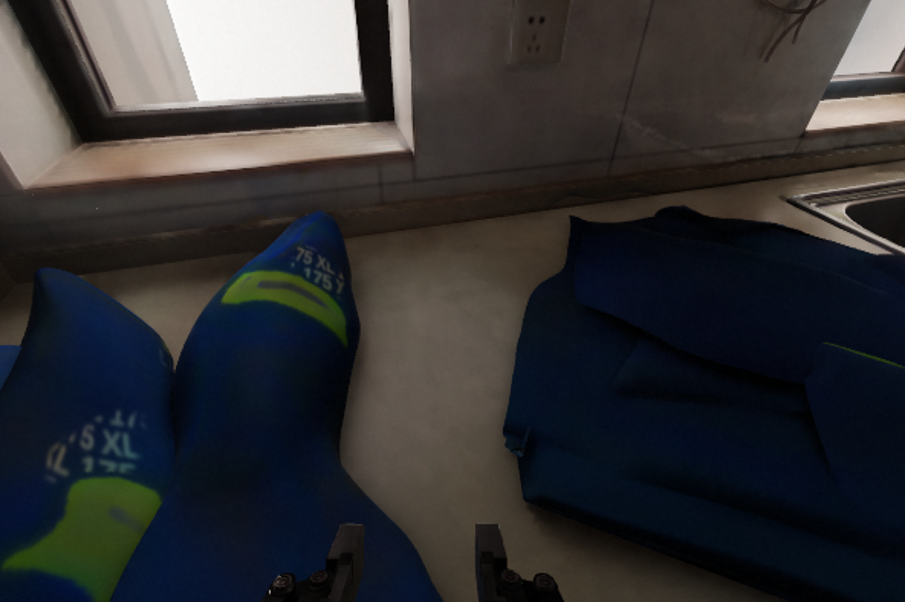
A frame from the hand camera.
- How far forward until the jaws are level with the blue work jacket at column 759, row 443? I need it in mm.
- 213 mm.
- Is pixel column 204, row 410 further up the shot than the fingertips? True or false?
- True.
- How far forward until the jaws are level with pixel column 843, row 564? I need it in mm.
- 148 mm.
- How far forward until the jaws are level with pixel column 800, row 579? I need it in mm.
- 138 mm.
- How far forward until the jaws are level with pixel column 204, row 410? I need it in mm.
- 173 mm.
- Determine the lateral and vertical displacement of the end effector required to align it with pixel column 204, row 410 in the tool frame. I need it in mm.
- 179 mm left, 14 mm down.
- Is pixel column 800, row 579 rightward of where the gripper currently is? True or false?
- True.
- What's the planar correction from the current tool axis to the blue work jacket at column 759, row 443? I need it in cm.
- 28.6 cm right, 5.8 cm down.
